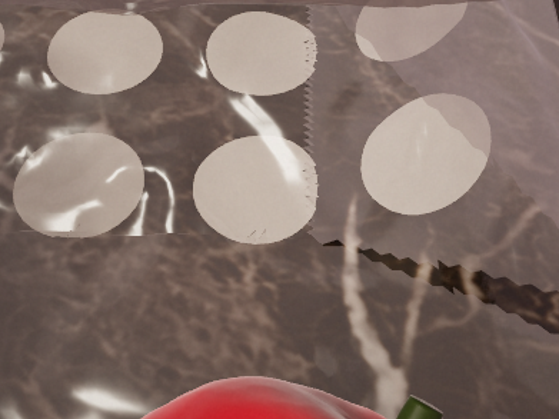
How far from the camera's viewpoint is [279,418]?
0.07 m

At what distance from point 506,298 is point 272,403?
3.60 inches

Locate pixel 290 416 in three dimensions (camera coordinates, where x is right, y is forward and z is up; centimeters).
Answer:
(0.1, 7.4, -2.2)

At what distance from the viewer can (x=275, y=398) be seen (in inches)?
3.07

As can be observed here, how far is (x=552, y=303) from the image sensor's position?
0.495ft

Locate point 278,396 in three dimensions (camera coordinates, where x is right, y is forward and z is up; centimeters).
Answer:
(0.0, 7.9, -2.1)

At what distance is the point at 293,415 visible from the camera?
7.4 centimetres

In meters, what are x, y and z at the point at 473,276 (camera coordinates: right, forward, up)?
(0.044, 0.155, -0.015)

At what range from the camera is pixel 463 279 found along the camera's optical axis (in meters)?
0.15

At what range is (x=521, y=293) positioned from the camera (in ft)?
0.50

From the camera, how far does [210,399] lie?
3.04 inches

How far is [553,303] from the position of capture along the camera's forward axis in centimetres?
15.1

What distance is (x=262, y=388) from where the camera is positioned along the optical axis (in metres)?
0.08
